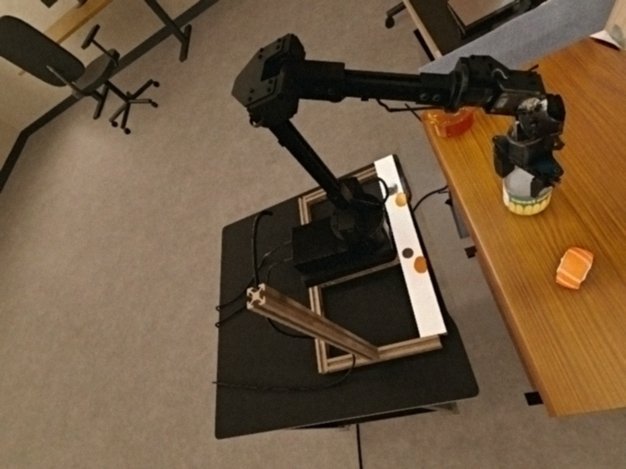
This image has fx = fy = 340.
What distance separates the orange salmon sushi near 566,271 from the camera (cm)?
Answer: Depth: 47.1 cm.
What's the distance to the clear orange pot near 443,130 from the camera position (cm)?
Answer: I'd estimate 66.6 cm.
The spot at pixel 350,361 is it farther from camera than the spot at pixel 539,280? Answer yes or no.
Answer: Yes.
